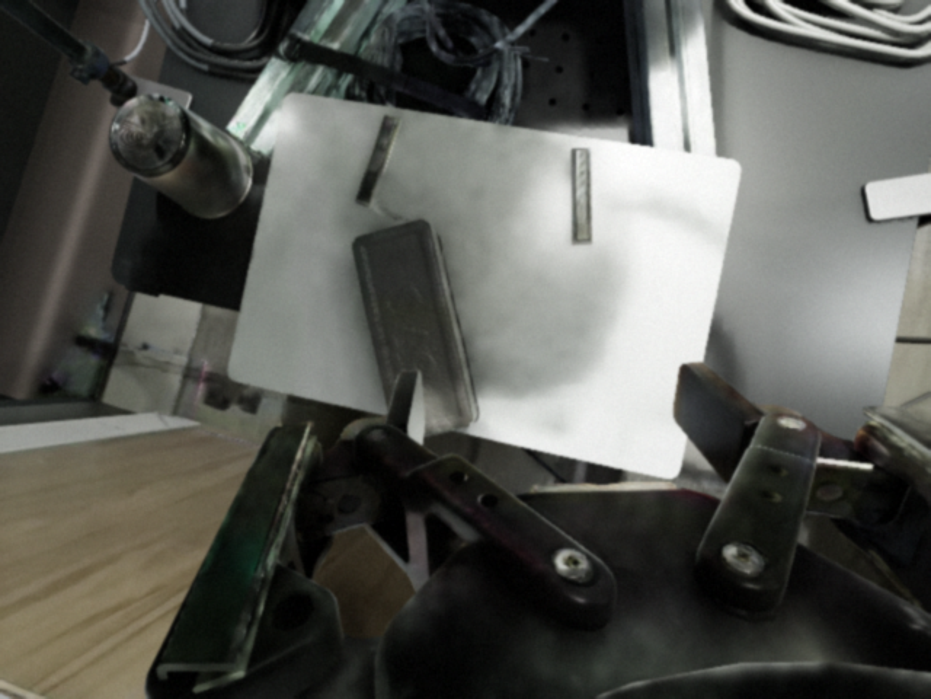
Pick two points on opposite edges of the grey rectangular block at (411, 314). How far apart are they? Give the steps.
Real size: about 12.5 cm
Opposite edges: (392, 227), (438, 433)
Apparent size = sqrt((438 - 392)^2 + (433 - 227)^2) = 211 px
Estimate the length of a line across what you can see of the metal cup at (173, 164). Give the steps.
Real size: about 6.1 cm
Opposite edges: (157, 190), (204, 119)
Apparent size = sqrt((204 - 157)^2 + (190 - 119)^2) = 85 px
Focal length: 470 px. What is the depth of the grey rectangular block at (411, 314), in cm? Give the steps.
Distance from the camera = focal length * real size / apparent size = 470 * 12.5 / 211 = 27.8 cm
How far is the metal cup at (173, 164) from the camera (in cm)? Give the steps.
Distance from the camera = focal length * real size / apparent size = 470 * 6.1 / 85 = 33.7 cm
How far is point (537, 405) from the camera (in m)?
0.30
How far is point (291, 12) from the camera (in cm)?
37.5
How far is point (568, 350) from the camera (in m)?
0.30
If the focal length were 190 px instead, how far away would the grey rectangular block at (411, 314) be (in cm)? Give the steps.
Distance from the camera = focal length * real size / apparent size = 190 * 12.5 / 211 = 11.3 cm
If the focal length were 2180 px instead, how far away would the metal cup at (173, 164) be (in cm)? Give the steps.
Distance from the camera = focal length * real size / apparent size = 2180 * 6.1 / 85 = 156.4 cm
